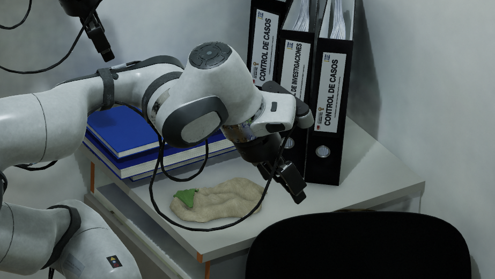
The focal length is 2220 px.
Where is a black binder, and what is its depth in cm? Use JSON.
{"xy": [328, 163], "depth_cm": 460.2}
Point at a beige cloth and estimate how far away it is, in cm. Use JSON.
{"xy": [220, 204], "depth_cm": 451.7}
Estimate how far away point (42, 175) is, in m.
4.737
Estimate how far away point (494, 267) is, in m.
4.515
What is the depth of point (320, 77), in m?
4.502
